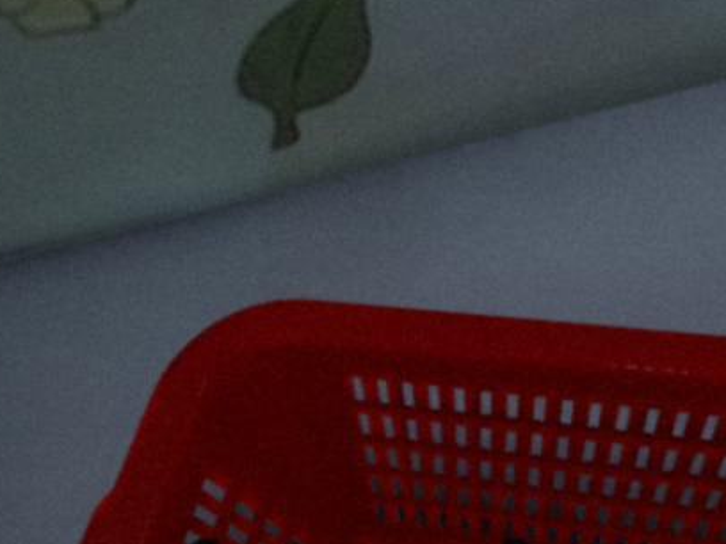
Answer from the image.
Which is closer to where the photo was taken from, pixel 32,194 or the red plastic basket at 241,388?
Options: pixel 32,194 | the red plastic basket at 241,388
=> the red plastic basket at 241,388
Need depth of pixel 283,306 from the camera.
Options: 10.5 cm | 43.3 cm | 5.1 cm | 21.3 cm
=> 21.3 cm
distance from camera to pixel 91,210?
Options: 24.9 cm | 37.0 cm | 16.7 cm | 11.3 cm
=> 37.0 cm
